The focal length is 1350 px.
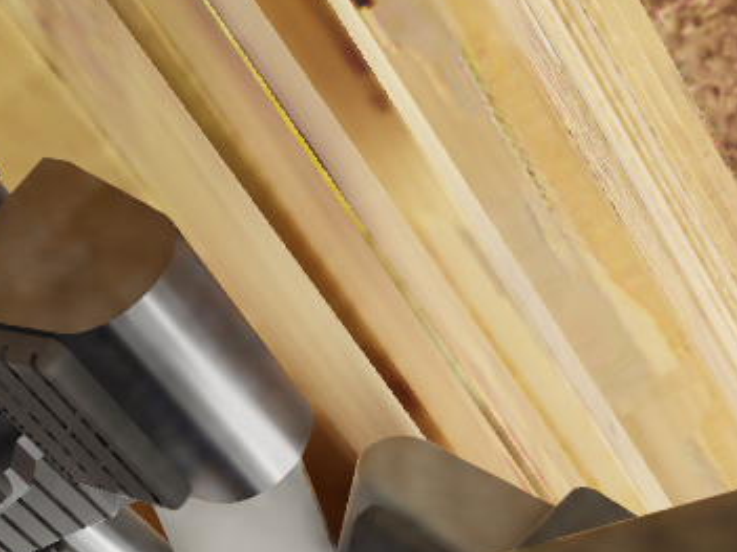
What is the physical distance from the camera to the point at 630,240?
0.509 m

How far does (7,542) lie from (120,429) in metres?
0.062

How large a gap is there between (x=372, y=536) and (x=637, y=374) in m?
0.379

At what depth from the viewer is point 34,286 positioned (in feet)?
0.344

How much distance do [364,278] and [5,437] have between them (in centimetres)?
19.6

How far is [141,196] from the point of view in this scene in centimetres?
22.6

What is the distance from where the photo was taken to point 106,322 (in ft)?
0.318

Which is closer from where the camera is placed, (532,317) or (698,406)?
(532,317)

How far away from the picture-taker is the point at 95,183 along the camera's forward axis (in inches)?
4.39

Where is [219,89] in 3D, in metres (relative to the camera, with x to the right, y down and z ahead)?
(-0.032, -0.040, 0.288)

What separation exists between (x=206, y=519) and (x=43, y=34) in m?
0.088

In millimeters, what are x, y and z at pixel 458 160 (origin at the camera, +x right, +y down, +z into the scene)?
(32, -42, 494)

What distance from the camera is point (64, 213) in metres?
0.110

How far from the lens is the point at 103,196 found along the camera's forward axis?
0.109m

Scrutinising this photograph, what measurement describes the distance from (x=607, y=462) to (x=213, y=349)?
410mm

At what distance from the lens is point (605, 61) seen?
0.941 metres

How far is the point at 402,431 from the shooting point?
29.3cm

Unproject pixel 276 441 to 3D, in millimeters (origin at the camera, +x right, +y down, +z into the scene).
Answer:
(-8, 14, 109)

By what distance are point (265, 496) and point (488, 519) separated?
31 millimetres
